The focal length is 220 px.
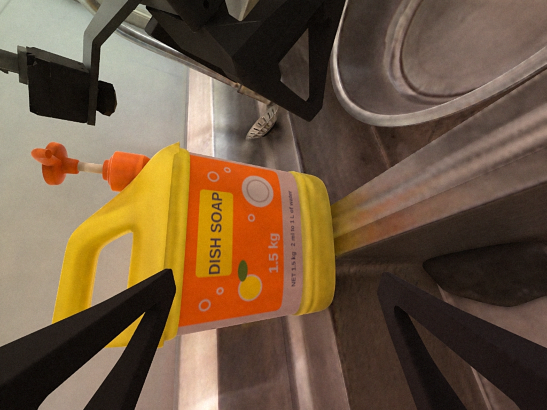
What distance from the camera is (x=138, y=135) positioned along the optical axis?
1.228 feet

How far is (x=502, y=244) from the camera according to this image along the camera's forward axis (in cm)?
25.7

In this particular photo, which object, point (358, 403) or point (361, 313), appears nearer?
point (358, 403)

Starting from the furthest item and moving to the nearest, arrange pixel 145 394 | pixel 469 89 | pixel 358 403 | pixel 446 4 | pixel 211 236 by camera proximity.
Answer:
pixel 446 4, pixel 469 89, pixel 145 394, pixel 358 403, pixel 211 236

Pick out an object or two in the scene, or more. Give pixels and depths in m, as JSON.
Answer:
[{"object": "yellow dish soap bottle", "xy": [260, 234], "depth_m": 0.194}]

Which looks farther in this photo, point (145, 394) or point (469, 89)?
point (469, 89)

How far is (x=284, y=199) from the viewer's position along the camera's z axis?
8.45 inches

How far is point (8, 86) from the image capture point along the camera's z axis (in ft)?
1.03

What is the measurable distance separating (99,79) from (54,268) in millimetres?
324

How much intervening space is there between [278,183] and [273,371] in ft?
0.74

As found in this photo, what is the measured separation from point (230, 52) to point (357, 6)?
1.569 ft

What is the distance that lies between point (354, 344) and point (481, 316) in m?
0.19

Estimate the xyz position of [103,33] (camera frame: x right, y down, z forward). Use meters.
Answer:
(-0.076, -0.077, 0.099)

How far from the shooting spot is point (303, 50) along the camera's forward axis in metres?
0.47

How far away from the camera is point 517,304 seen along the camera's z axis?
25.9cm

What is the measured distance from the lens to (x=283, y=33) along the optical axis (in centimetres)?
8.9

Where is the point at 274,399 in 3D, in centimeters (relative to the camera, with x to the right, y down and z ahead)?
(0.2, 22.3, 25.6)

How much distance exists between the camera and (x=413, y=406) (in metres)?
0.23
